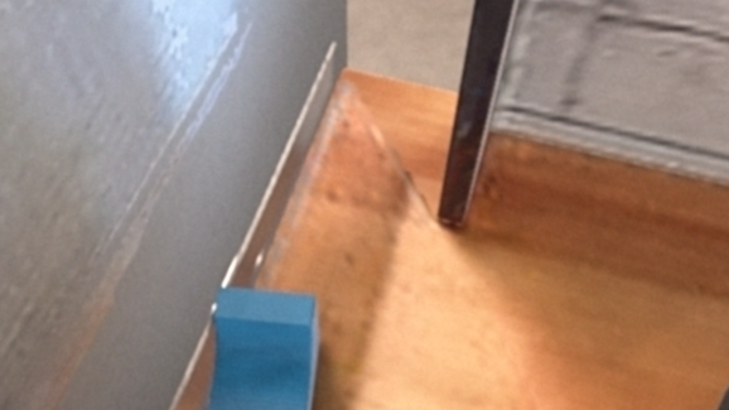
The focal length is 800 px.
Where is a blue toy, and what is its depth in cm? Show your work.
Pixel: (270, 369)
Edge pixels: (214, 369), (313, 382)
Span in the image = √((313 - 214)² + (382 - 369)²) = 100 px
Actual span ≈ 3.1 cm
Depth = focal length · actual span / span in the image = 800 · 3.1 / 100 = 24.8 cm
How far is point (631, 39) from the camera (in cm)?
25.6
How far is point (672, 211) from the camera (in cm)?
29.1
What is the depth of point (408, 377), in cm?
25.9
